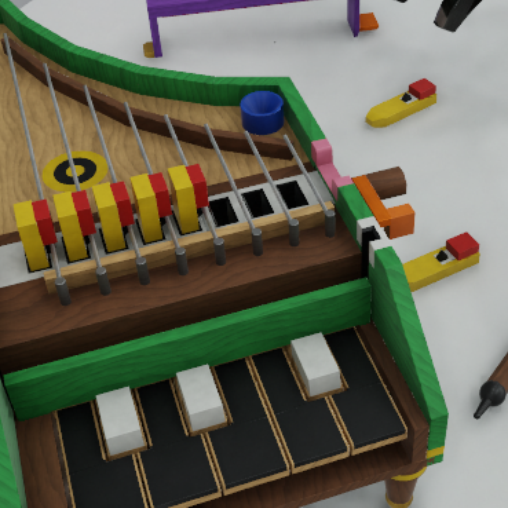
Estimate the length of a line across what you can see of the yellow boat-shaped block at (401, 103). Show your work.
Physical size ≈ 5.7 cm
Edges: (364, 121), (436, 87)
Size in the image = √((436 − 364)² + (121 − 87)²) = 80 px
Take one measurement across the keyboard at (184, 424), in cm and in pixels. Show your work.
Physical size ≈ 15.9 cm
Edges: (22, 469), (398, 367)
Size in the image = √((398 − 22)² + (469 − 367)²) = 390 px
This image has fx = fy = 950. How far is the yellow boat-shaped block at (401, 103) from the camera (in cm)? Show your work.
Depth = focal length × physical size ÷ size in the image = 950 × 5.7 ÷ 80 = 67.7 cm
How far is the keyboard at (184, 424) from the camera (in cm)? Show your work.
Depth = focal length × physical size ÷ size in the image = 950 × 15.9 ÷ 390 = 38.7 cm
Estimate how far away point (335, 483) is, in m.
0.396
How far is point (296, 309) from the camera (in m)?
0.405
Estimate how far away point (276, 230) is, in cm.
42.7
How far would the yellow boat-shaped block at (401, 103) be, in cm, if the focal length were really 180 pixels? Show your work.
Depth = focal length × physical size ÷ size in the image = 180 × 5.7 ÷ 80 = 12.8 cm
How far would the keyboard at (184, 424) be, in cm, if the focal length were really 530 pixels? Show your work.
Depth = focal length × physical size ÷ size in the image = 530 × 15.9 ÷ 390 = 21.6 cm
